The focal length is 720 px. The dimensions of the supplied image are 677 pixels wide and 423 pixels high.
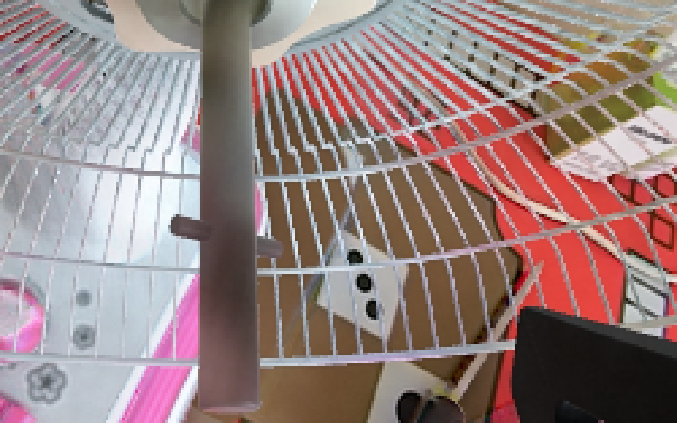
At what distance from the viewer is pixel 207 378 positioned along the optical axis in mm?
95

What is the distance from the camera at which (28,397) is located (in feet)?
1.239

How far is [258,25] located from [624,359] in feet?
0.262

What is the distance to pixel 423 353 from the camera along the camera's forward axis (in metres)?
0.308

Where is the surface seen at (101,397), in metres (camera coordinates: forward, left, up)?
(0.395, 0.131, -0.102)

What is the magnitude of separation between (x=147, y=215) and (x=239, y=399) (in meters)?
0.352

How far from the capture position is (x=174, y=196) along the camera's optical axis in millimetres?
442

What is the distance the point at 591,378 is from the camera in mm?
89

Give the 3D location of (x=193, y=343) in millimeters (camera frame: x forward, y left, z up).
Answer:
(444, 90, -80)

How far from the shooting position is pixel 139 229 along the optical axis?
0.430 metres

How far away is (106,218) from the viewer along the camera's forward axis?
421mm

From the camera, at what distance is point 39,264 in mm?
401

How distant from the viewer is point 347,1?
13.1cm

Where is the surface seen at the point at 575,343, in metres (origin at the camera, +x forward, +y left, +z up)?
(0.092, -0.027, -0.015)
